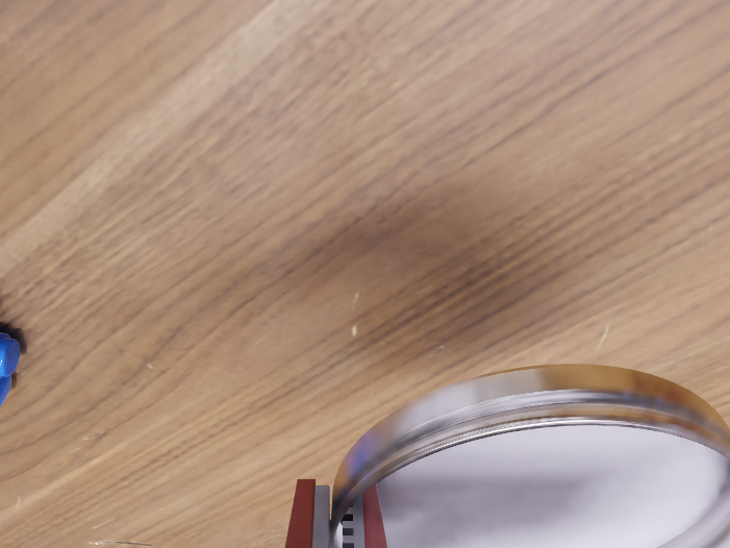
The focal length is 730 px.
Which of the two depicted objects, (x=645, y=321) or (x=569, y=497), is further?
(x=645, y=321)

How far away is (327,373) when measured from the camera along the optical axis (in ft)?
1.029

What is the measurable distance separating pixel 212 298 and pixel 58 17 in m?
0.117

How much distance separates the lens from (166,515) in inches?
15.57

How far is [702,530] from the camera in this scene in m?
0.167

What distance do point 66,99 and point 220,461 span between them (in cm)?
19.6

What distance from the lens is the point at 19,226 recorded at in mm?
272

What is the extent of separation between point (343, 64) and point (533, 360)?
0.481 feet

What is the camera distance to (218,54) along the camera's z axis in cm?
22.4

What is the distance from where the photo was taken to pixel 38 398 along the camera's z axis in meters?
0.338

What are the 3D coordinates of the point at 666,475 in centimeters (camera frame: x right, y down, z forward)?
(6.3, 4.2, 15.6)

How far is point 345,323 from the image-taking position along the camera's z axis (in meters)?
0.294

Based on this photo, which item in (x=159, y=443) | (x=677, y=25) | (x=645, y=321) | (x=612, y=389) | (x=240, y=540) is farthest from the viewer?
(x=240, y=540)

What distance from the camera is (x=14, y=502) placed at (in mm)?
398

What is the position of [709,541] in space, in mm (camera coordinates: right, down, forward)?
(75, 58, 163)

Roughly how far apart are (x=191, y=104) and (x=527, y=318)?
148 millimetres

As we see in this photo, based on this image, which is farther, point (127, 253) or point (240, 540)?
point (240, 540)
